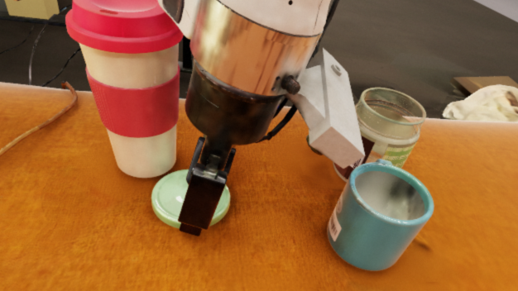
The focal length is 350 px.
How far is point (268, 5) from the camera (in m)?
0.204
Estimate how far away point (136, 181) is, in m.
0.399
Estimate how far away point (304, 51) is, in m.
0.235
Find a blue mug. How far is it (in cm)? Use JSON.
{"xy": [361, 220], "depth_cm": 32.1}
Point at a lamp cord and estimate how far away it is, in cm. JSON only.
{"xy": [10, 145], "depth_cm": 38.4}
